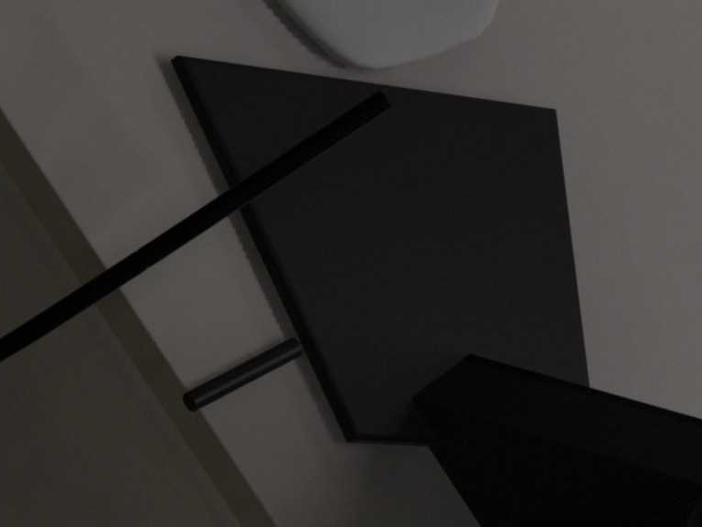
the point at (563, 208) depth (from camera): 1.47 metres
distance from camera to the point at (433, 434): 1.41 metres
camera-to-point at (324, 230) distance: 1.41 metres
